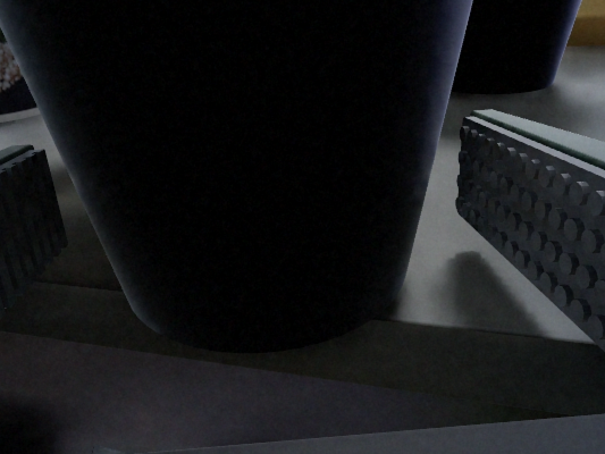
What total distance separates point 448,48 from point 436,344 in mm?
52

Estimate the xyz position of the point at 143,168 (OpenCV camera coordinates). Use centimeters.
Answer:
(-2.2, -0.8, 6.8)

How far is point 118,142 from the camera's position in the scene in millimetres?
67

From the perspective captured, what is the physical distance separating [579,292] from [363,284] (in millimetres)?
32

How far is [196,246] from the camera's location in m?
0.074

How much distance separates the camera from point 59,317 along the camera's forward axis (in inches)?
4.57

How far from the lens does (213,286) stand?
3.10 inches

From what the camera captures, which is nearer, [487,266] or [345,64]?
[345,64]

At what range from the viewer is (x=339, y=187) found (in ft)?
0.235

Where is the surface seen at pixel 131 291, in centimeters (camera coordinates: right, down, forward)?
(-3.1, 1.2, 9.1)

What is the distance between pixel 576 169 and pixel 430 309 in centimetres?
3.9

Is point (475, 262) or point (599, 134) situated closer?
point (475, 262)

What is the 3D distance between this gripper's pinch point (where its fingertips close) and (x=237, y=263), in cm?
5.1

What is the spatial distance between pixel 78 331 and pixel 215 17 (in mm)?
90

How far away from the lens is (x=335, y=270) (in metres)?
0.081

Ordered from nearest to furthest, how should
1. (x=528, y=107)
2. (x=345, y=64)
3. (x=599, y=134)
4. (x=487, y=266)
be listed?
(x=345, y=64) < (x=487, y=266) < (x=599, y=134) < (x=528, y=107)

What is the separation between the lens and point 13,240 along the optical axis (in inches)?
3.44

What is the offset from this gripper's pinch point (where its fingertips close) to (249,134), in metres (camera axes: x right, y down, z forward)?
(0.004, 0.003, -0.059)

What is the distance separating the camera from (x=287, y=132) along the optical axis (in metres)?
0.064

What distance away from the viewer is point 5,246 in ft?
0.279

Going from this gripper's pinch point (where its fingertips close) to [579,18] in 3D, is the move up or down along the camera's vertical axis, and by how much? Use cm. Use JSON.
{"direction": "up", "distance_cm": 12.0}

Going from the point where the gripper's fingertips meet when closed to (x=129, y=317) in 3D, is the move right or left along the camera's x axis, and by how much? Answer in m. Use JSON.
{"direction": "left", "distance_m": 0.028}

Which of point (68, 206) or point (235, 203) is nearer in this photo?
point (235, 203)

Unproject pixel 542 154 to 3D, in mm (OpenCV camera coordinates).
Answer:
(36, -11, 77)

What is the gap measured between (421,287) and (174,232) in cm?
5.4

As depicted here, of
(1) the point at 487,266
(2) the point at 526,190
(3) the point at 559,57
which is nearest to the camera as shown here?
(2) the point at 526,190
